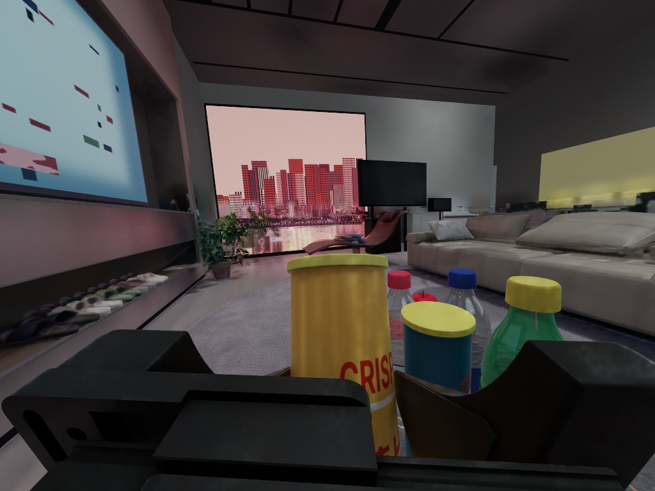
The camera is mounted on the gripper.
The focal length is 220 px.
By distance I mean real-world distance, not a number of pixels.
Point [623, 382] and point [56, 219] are 156.8 cm apart.
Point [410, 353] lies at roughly 22.7 cm from the camera.
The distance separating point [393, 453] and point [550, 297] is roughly 15.0 cm.
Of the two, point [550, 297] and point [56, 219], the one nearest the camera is point [550, 297].
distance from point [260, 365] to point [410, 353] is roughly 102.3 cm
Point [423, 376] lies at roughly 21.7 cm from the camera.
